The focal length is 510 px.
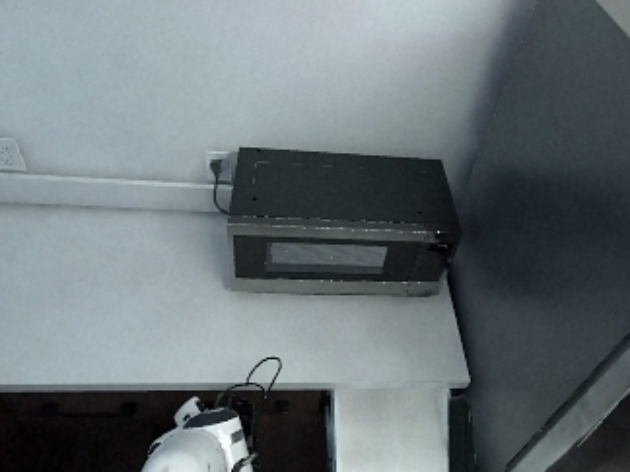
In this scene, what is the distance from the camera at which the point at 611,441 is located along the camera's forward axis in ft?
2.81

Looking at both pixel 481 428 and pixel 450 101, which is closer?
pixel 481 428

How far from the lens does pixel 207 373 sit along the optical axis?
1332 millimetres

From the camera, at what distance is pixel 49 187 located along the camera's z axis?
1627 mm

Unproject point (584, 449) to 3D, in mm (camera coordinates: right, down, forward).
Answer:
(479, 379, 885)

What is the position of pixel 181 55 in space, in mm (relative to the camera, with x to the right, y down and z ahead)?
(-337, -465, 1313)

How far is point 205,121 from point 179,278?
0.46 meters

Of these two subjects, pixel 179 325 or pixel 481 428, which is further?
pixel 179 325

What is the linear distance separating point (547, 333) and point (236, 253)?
30.43 inches

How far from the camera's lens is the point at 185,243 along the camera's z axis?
1609mm

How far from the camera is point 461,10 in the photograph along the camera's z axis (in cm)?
120.6

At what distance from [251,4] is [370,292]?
83.5 centimetres

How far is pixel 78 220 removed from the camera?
1.64m

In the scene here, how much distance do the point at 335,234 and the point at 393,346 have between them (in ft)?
1.22

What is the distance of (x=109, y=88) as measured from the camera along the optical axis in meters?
1.39

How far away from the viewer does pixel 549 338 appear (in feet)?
3.17

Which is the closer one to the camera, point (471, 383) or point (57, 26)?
point (57, 26)
